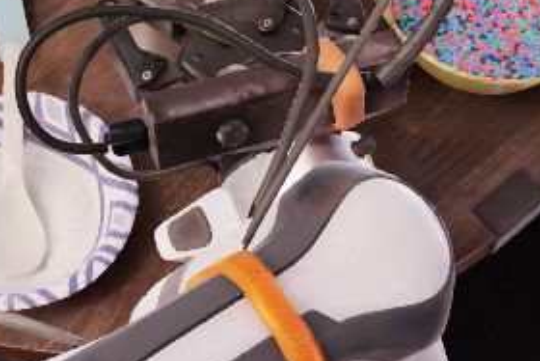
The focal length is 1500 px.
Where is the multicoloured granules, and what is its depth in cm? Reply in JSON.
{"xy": [481, 8], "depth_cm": 104.4}
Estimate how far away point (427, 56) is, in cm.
97.0
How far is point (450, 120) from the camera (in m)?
1.03
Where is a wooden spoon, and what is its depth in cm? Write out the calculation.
Pixel: (6, 234)
Endpoints: (14, 42), (14, 276)
Span in the image = 276 − 42 = 234 px
Actual span ≈ 14.7 cm
Distance = focal length × actual span ÷ span in the image = 1500 × 14.7 ÷ 234 = 94.2 cm
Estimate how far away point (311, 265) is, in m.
0.66
